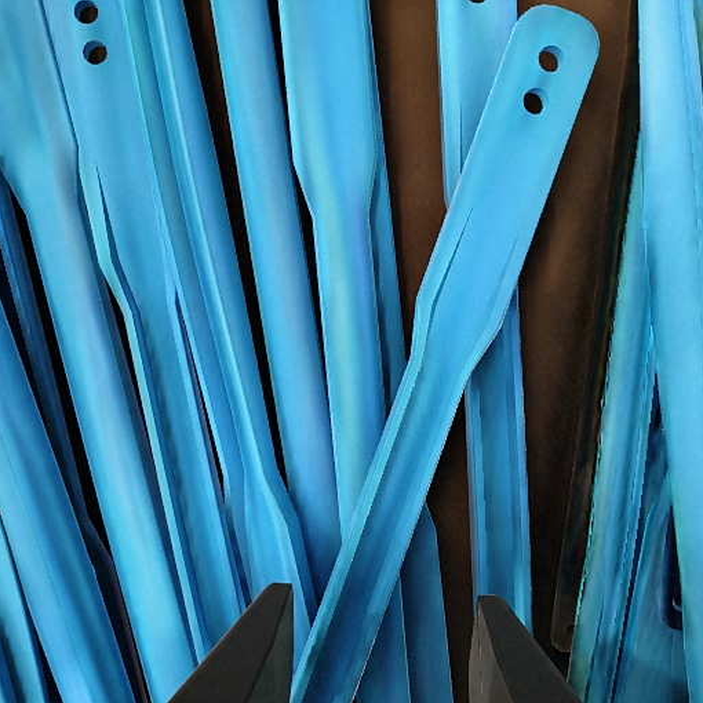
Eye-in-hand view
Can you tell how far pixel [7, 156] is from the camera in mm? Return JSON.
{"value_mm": 119}
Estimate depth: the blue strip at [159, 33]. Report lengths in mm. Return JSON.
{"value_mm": 114}
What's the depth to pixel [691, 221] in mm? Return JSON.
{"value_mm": 103}
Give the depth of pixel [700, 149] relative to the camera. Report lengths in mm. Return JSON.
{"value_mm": 105}
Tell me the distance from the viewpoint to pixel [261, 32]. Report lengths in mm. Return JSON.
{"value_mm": 117}
